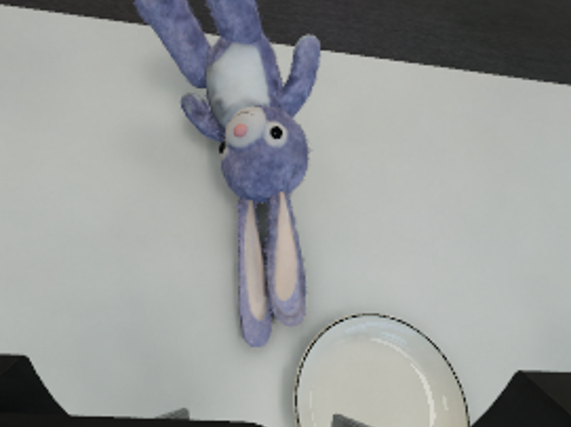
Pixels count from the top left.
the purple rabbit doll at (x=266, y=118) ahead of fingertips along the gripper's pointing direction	27 cm
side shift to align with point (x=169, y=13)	left 11 cm
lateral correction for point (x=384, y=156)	right
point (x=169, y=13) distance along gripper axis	32 cm
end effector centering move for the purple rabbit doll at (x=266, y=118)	right 0 cm; up 13 cm
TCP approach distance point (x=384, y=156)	40 cm
